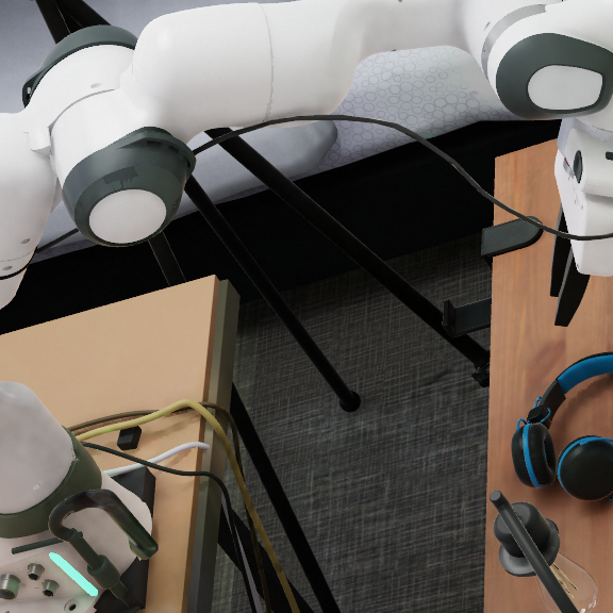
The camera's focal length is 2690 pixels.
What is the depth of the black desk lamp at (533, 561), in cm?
216.2
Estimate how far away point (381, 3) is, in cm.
245.5
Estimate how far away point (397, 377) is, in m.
3.956
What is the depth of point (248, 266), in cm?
354.1
